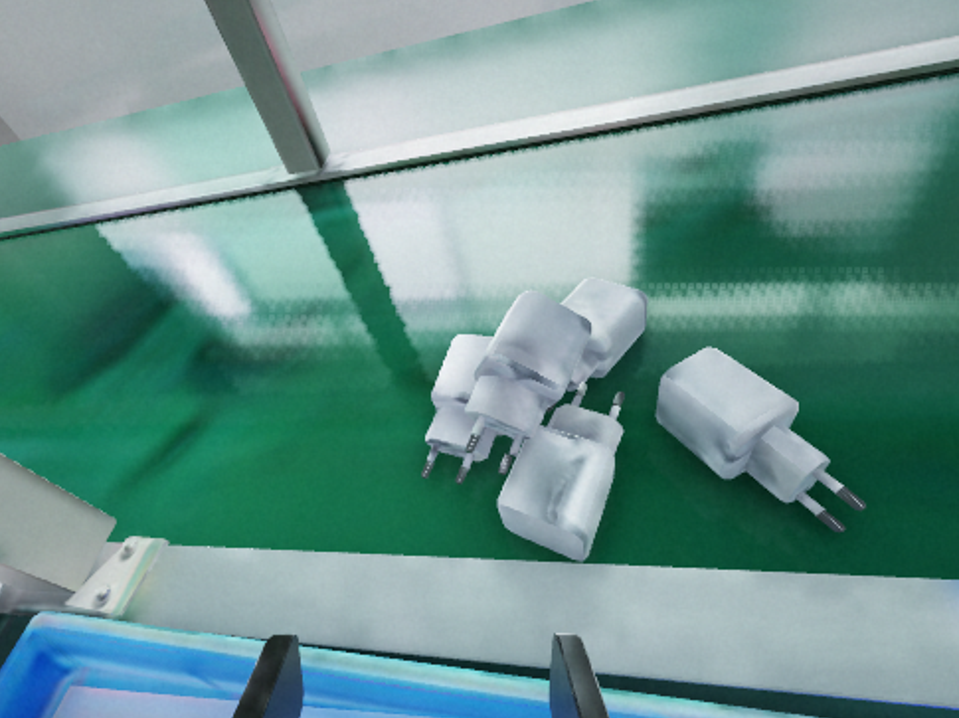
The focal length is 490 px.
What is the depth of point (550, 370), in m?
0.214
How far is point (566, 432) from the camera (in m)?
0.224
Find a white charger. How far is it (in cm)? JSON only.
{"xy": [550, 343], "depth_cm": 21.9}
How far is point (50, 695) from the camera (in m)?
0.210
